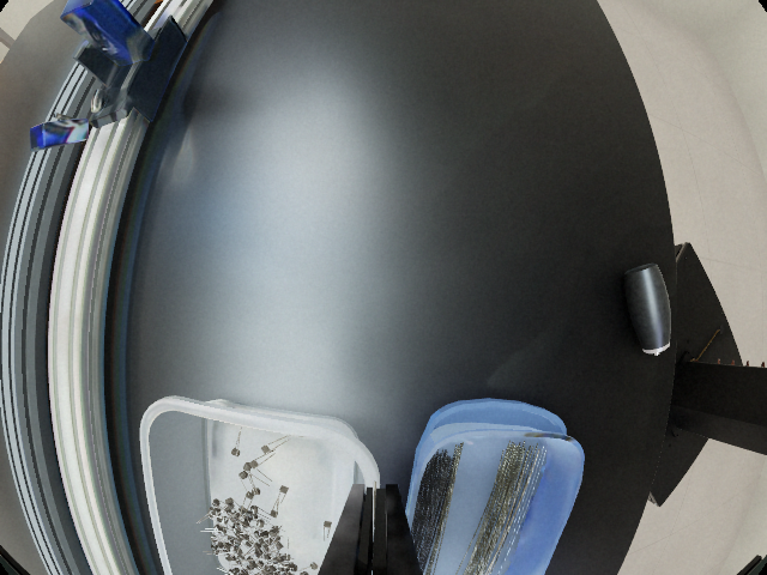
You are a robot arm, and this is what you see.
Before grasping, in my camera's picture, do I need to go up or down to point straight at the blue container @ 523,558? Down
The gripper needs to line up with the black barrel-shaped cylinder @ 654,332; what side-to-side move does that take? 152 mm right
In image terms, is the blue container @ 523,558 left of the end effector? (yes/no) No
Tool tip moves 20 mm along its heading. Still short of the black barrel-shaped cylinder @ 654,332 afterwards? (yes/no) Yes
How far forward must the end effector still travel before its fingertips draw level with the blue container @ 523,558? 48 mm
Where does the black barrel-shaped cylinder @ 654,332 lie vertically with respect to the gripper's line of approach, according to the wrist camera? 56 mm up
